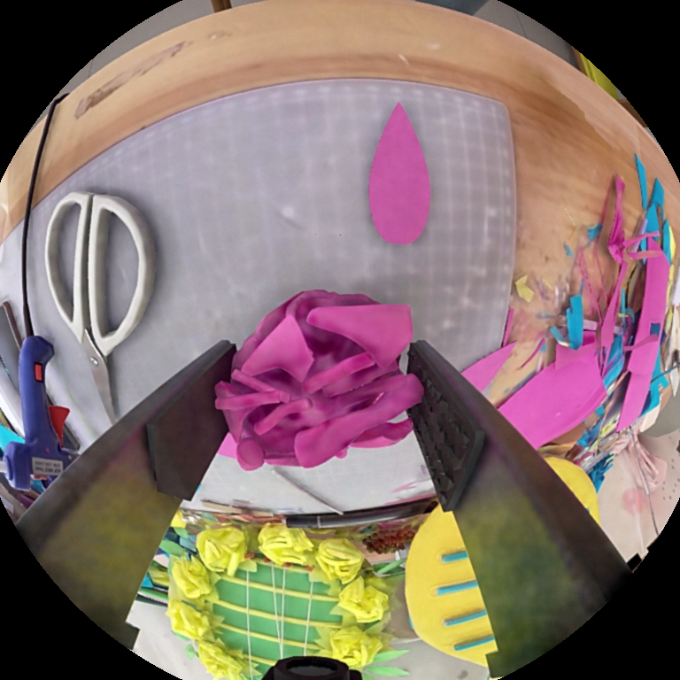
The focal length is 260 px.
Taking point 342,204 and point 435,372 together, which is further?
point 342,204

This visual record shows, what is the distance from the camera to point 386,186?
3.53 inches

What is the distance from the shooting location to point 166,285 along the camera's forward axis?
103 millimetres

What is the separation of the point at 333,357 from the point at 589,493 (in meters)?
0.315

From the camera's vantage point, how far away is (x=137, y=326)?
110 mm

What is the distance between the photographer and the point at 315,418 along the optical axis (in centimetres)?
7.4

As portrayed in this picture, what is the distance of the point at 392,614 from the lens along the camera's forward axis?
5.73 inches

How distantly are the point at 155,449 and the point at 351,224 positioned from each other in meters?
0.101

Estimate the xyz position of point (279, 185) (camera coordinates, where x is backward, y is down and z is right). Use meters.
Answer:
(-0.089, -0.062, -0.024)

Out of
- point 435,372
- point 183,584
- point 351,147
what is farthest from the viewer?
point 183,584

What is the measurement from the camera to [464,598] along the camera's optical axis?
0.413 feet

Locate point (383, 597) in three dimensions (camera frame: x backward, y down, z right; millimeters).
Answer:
(-153, 240, 41)

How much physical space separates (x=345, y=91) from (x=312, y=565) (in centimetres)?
34.9

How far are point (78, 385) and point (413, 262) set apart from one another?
244 mm

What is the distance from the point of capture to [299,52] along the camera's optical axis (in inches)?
2.38

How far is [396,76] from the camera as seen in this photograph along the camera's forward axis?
0.069m

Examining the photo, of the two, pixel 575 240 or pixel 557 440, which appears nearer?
pixel 575 240
